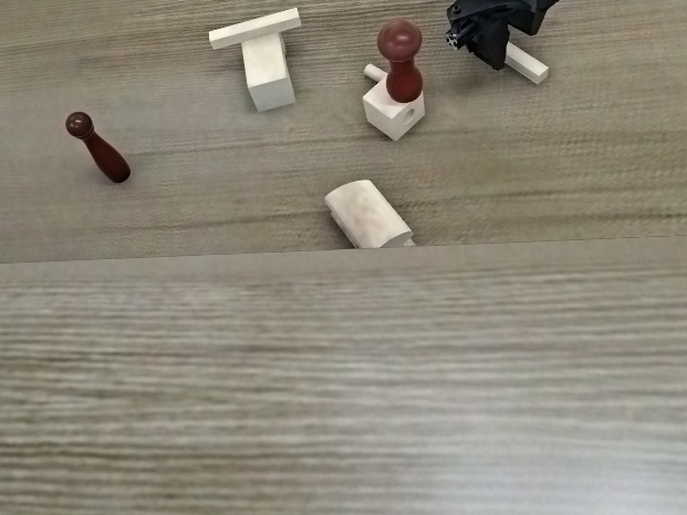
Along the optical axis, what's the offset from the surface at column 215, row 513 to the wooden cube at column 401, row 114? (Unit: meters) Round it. about 0.20 m
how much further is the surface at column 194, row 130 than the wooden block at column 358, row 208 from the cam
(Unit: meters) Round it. about 0.09 m
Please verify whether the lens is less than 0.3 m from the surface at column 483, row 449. yep
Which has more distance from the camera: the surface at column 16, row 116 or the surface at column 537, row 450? the surface at column 16, row 116
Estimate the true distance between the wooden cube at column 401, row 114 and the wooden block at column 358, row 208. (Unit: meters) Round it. about 0.08 m
